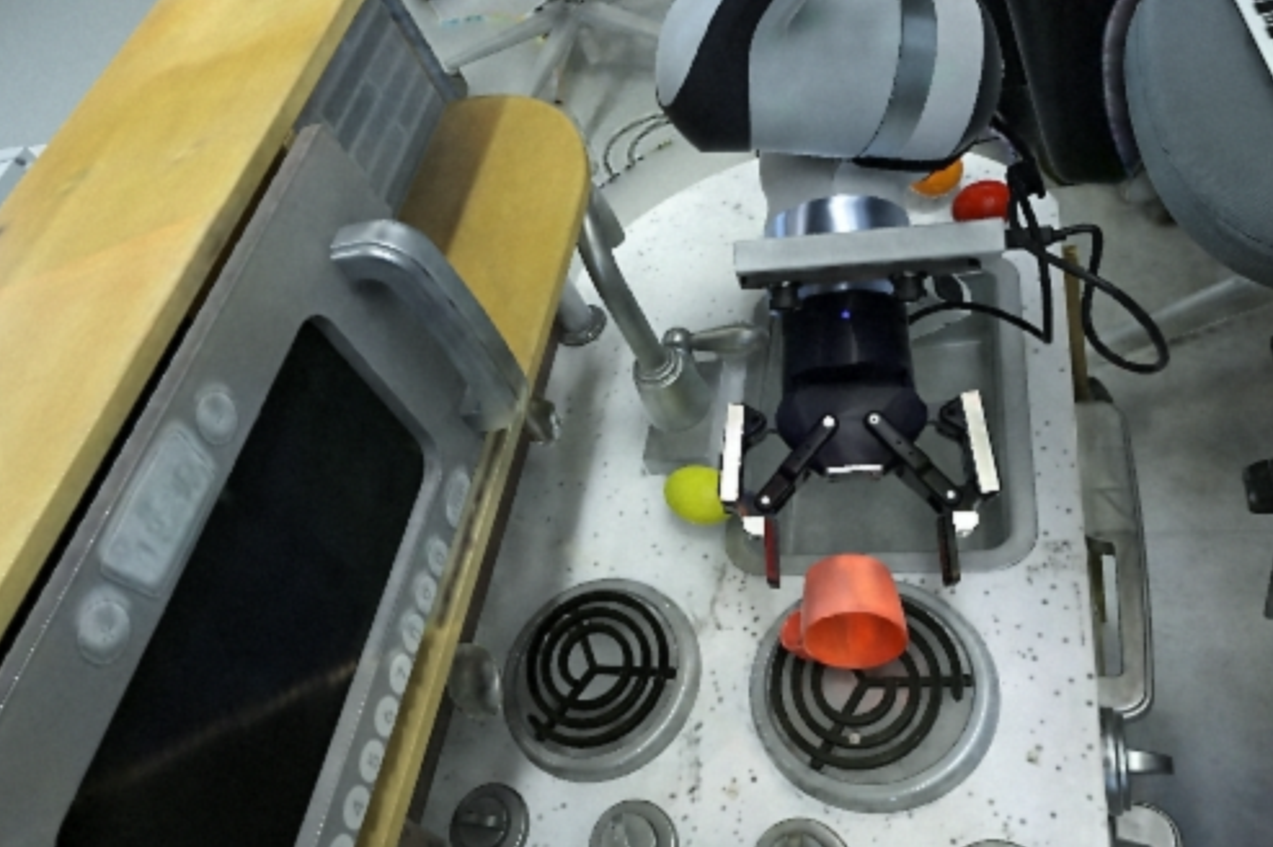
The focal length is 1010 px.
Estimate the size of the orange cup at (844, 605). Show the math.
True size ≈ 6.5 cm
Opposite edges: (844, 555), (844, 668)
Apparent size = 668 - 555 = 113 px
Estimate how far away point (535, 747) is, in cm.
62.2
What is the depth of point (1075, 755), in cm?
50.3
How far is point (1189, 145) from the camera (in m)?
0.833
